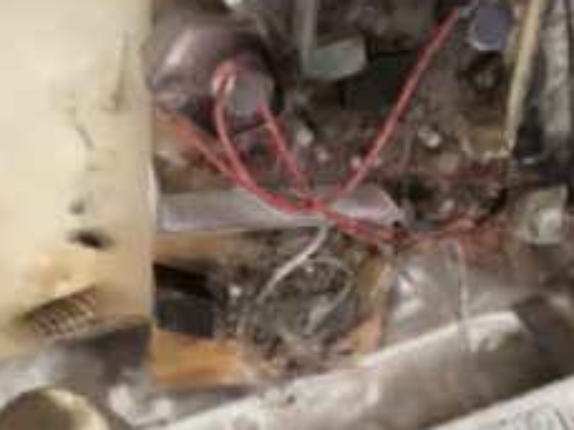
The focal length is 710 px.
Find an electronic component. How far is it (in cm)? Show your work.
Pixel: (550, 237)
Edge pixels: (546, 186), (569, 276)
Size in the image = sqrt((569 - 546)**2 + (276 - 186)**2) = 93 px
Actual size ~ 6.3 cm
Distance = focal length * actual size / size in the image = 710 * 6.3 / 93 = 48.1 cm
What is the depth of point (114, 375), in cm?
50.1
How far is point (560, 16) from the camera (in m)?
0.583
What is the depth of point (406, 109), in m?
0.393
